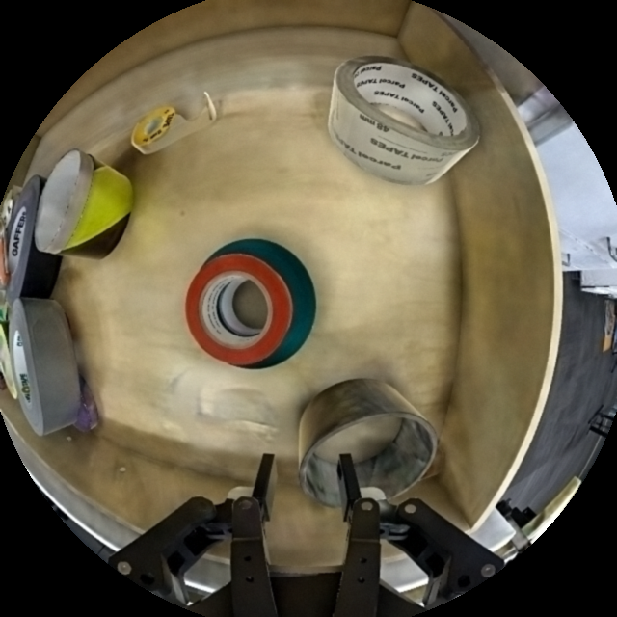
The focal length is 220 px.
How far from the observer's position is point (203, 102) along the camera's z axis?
0.411 feet

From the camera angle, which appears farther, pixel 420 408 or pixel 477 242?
pixel 420 408

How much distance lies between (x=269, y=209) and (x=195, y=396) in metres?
0.142

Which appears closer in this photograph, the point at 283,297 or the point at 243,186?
the point at 283,297

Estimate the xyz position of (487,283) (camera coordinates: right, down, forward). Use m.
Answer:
(0.115, -0.016, 0.112)

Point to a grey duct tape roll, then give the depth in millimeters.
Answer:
(65, 367), 107 millimeters

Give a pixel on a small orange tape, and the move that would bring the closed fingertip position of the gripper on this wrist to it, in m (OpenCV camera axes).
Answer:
(208, 275), offset (-0.045, -0.111, -0.016)

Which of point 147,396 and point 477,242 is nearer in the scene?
point 477,242

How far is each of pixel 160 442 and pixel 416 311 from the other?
237 mm

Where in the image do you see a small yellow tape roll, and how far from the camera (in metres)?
[149,132], 0.121 metres

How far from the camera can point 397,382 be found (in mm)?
143

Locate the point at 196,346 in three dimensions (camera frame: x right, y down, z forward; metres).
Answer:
(-0.077, 0.026, 0.139)

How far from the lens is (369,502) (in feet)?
0.225

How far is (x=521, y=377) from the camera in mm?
78

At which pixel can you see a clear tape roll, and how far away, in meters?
(399, 156), 0.101 meters

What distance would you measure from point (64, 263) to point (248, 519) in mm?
281

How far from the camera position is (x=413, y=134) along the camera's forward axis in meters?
0.083

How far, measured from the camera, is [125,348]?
139 mm

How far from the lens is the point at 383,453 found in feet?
0.468

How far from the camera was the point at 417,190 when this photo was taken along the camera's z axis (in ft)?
0.440

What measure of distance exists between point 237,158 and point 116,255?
0.413 feet
